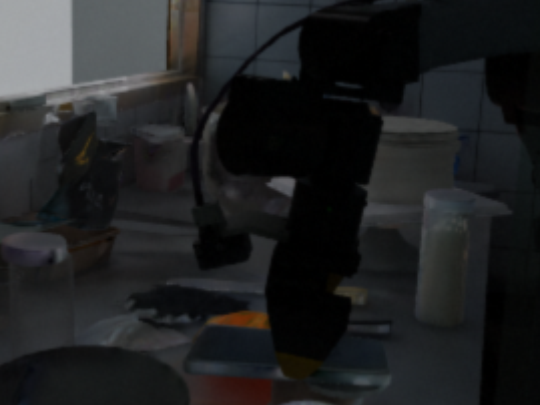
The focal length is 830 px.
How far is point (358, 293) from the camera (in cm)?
117.4
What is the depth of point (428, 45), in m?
0.634
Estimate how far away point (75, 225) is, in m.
1.227
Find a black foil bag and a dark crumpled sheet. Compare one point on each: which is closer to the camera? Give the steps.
Black foil bag: at (87, 173), depth ≈ 124.8 cm
Dark crumpled sheet: at (183, 309), depth ≈ 110.2 cm
Compare the depths: 110.2 < 124.8
Closer: dark crumpled sheet
